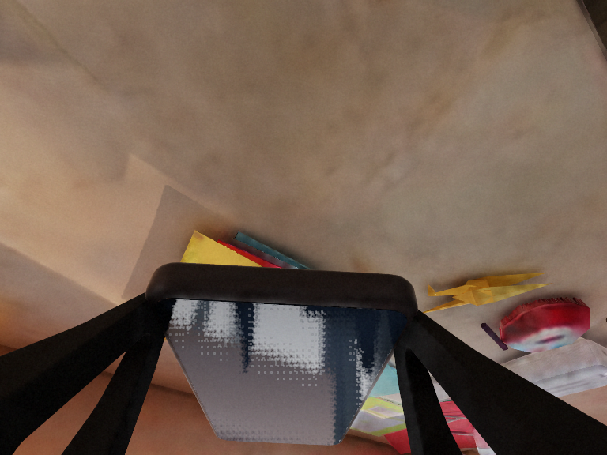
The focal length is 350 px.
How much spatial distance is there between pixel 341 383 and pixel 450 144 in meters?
0.13

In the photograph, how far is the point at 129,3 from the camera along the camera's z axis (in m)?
0.14

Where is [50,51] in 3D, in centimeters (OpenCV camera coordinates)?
(-11.0, -7.6, 15.0)

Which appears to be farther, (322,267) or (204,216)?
(322,267)

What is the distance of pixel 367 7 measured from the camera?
135 millimetres

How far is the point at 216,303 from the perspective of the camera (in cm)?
9.5

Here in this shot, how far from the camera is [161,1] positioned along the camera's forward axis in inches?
5.32

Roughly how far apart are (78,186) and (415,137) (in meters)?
0.20

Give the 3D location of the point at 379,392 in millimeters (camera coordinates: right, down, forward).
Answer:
(97, 212, 444)

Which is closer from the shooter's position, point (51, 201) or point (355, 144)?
point (355, 144)

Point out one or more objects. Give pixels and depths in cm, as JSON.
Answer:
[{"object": "yellow paper crane", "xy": [480, 293], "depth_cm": 26.1}, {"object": "origami sheets", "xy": [252, 250], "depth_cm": 23.6}]

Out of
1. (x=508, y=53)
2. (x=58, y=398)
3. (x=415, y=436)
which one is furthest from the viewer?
(x=508, y=53)

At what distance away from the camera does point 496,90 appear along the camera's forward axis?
0.519ft

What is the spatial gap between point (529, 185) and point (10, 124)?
28.1cm

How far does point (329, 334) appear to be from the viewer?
106 mm

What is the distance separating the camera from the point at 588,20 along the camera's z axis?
137 mm

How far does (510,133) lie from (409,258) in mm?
107

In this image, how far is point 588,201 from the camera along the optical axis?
20.6cm
